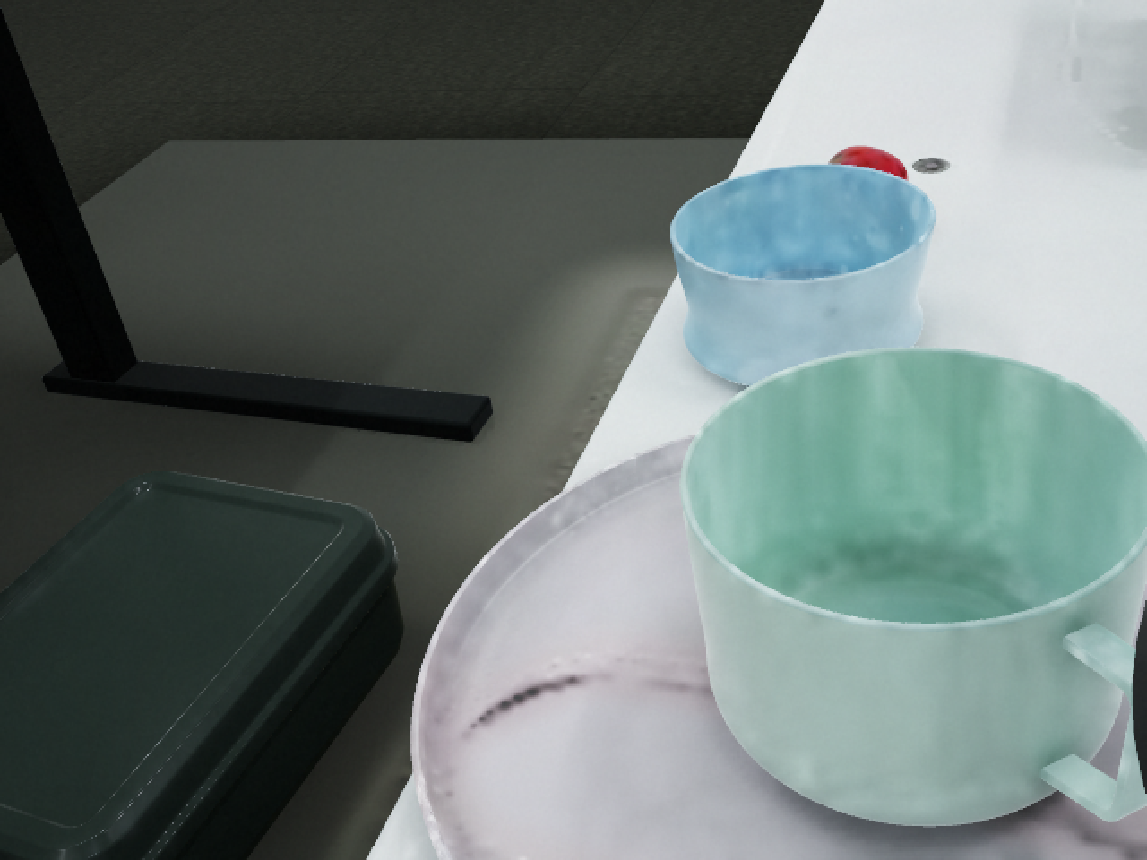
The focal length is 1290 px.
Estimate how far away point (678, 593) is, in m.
0.451
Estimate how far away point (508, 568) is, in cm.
47.1
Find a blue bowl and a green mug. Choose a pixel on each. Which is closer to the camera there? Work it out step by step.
Blue bowl: at (834, 230), depth: about 60.9 cm
Green mug: at (1006, 588), depth: about 42.2 cm
Depths: 42.2 < 60.9
Answer: green mug
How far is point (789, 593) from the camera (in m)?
0.434
